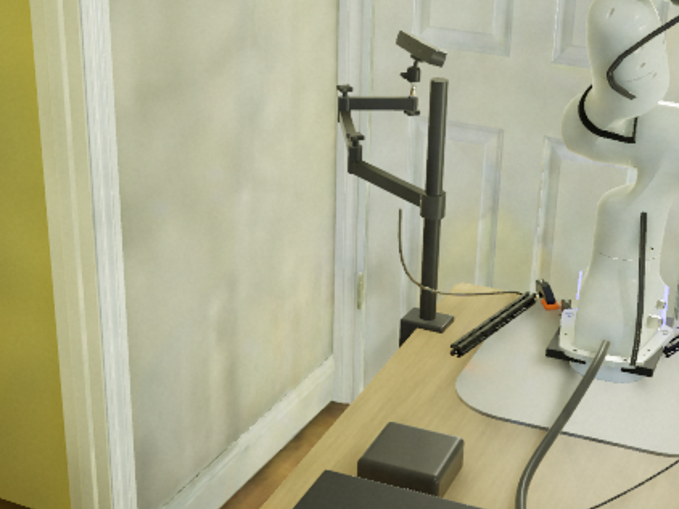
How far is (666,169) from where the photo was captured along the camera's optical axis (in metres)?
1.89

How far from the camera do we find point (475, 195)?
10.004ft

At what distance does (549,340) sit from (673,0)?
25.36 inches

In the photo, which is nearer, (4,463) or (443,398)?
(443,398)

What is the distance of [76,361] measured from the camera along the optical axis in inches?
94.82

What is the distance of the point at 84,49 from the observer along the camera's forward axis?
2169mm

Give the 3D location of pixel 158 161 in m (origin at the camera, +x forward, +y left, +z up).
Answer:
(2.449, 0.352, 0.180)

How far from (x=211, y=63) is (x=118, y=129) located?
0.33 metres

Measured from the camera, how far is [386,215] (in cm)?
318.2

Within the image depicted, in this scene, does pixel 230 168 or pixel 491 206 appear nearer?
pixel 230 168

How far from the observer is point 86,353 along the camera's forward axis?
240.0cm

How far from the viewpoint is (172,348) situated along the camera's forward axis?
2628mm

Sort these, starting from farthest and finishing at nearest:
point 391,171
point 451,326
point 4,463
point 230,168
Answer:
1. point 391,171
2. point 4,463
3. point 230,168
4. point 451,326

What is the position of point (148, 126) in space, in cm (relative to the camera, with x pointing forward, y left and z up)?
(239.6, 36.2, 24.3)

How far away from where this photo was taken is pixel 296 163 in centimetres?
298.6

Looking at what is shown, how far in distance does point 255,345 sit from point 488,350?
1.02 m

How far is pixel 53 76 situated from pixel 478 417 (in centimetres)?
95.8

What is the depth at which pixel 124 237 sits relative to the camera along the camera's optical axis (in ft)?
7.85

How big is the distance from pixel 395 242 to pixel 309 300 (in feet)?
0.86

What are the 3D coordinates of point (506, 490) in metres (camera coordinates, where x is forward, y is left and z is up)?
(1.675, -0.225, -0.318)

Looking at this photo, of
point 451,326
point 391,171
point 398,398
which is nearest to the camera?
point 398,398

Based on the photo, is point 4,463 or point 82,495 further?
point 4,463

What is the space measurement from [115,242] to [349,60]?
961 millimetres
